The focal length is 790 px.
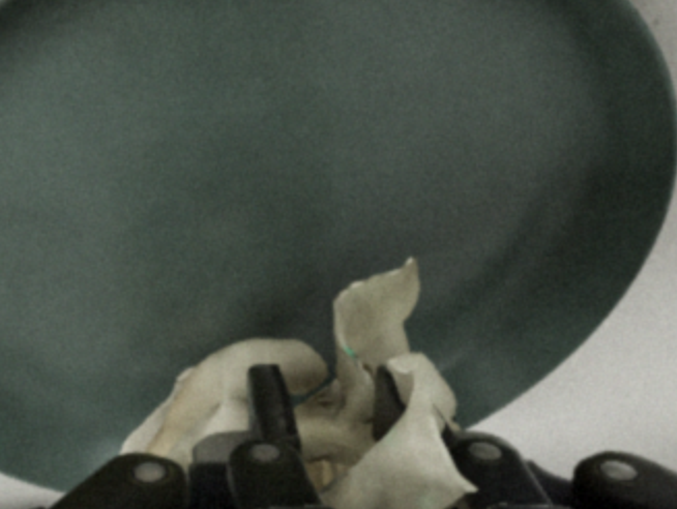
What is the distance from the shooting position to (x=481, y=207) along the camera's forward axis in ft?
0.928

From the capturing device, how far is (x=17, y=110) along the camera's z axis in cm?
20.3

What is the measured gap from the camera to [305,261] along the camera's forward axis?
27.9cm

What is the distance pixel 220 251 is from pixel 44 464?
113 mm

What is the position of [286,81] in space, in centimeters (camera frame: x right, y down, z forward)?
(-1.6, -4.9, 22.2)

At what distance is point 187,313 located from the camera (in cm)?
28.2

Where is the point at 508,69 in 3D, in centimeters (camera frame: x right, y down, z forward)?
(4.7, -5.4, 24.2)

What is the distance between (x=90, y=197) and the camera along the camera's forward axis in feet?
0.759

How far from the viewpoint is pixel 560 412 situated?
1.374 feet

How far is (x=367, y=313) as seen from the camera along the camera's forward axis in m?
0.220

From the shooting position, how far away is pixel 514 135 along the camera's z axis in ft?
0.859

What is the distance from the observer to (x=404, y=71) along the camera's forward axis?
23.1cm

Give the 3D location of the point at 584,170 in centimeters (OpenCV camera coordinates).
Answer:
(7.8, -2.8, 27.7)
